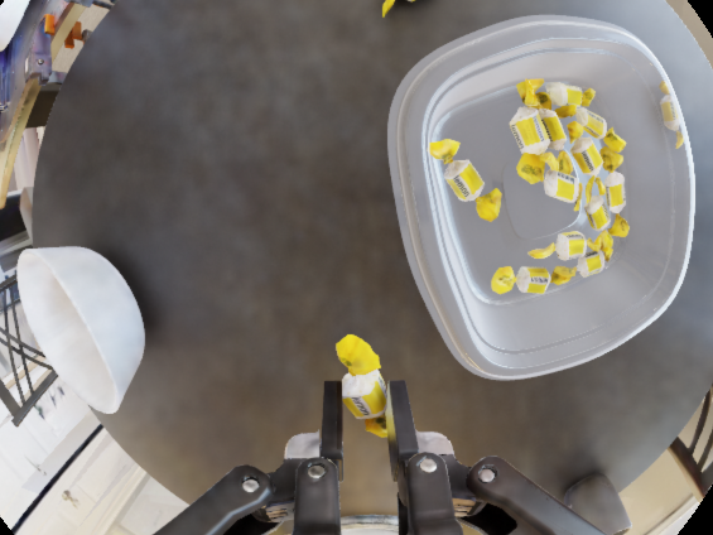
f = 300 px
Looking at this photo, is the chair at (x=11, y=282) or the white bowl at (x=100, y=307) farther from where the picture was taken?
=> chair
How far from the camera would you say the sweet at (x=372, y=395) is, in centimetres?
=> 10.6
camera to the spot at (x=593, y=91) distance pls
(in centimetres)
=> 11.3
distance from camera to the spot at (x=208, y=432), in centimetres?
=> 27.6
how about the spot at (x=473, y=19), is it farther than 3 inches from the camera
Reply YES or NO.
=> YES.
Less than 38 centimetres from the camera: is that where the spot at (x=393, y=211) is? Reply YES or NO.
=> YES.
